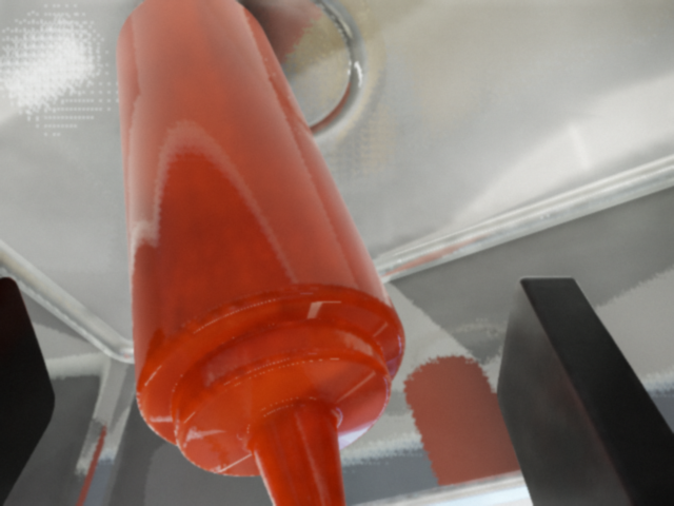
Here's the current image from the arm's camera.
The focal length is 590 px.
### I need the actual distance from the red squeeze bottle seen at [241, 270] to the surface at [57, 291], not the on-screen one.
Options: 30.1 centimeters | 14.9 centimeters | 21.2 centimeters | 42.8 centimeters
14.9 centimeters

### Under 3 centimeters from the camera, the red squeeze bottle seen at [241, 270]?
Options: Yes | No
No

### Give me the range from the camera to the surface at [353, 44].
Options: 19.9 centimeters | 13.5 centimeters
13.5 centimeters

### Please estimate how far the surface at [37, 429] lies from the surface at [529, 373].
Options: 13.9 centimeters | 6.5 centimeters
6.5 centimeters

